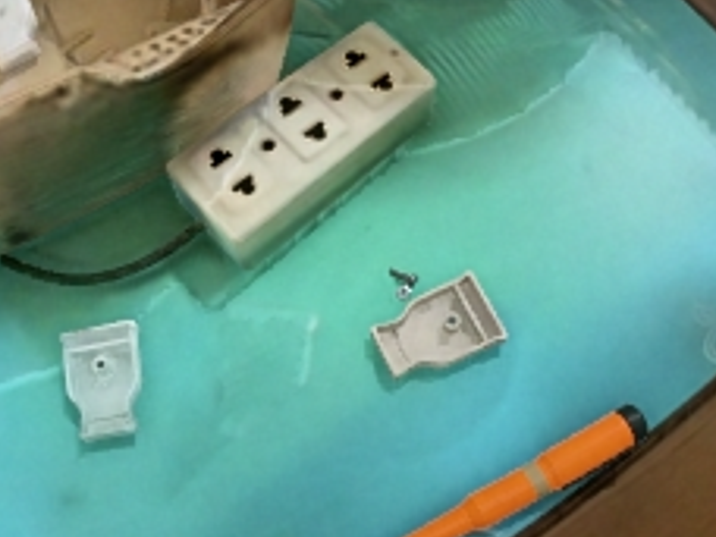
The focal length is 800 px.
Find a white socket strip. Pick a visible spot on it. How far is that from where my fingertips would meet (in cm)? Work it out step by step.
Where the fingertips would meet: pixel (396, 317), depth ≈ 7.7 cm
White socket strip: pixel (381, 86), depth ≈ 30.3 cm
Forward = object depth - fingertip depth = 30.3 - 7.7 = 22.6 cm
Right of the fingertips ≈ -1.3 cm
Down from the fingertips ≈ -4.3 cm
Straight-line distance = √(forward² + right² + down²) = √(22.6² + (-1.3)² + (-4.3)²) = 23.0 cm
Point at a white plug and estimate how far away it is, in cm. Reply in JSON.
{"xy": [14, 20], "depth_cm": 32.6}
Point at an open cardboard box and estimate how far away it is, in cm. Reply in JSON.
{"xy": [80, 117], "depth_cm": 22.8}
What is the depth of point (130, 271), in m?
0.283
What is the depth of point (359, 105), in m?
0.298
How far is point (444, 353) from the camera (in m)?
0.275
